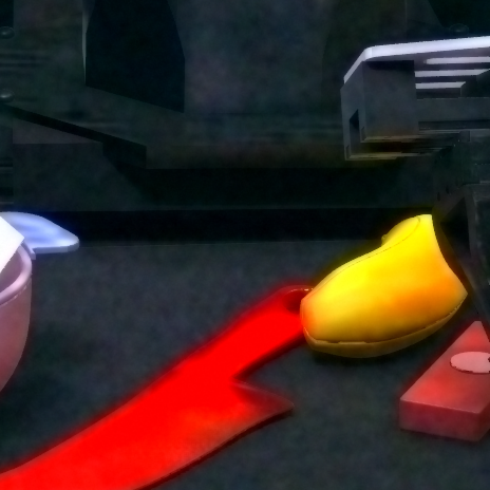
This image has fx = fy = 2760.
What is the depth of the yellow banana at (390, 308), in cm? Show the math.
True span ≈ 3.5 cm
Endpoints: (354, 259), (416, 343)
Span in pixels = √((416 − 354)² + (343 − 259)²) = 104 px
Distance = focal length × true span ÷ span in pixels = 2760 × 3.5 ÷ 104 = 92.9 cm
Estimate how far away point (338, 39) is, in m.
1.053
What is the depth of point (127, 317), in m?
0.987
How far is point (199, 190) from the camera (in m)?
1.044
